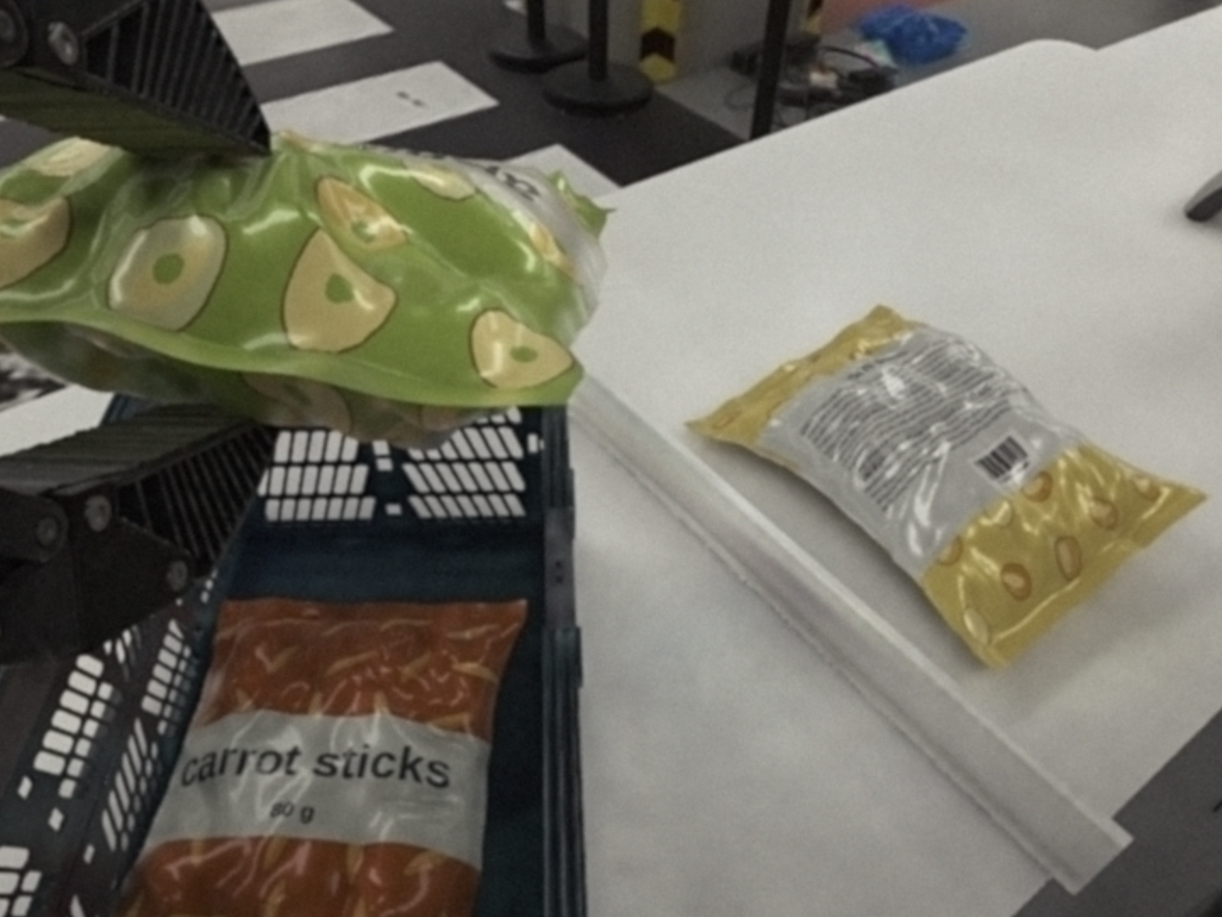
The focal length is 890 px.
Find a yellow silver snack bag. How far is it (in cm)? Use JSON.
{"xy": [888, 417], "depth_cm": 51.8}
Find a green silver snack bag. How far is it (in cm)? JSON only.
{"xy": [349, 300], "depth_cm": 15.0}
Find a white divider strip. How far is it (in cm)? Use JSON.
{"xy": [821, 616], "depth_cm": 47.7}
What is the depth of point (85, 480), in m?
0.131
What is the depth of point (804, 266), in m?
0.751
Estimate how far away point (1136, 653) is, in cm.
48.1
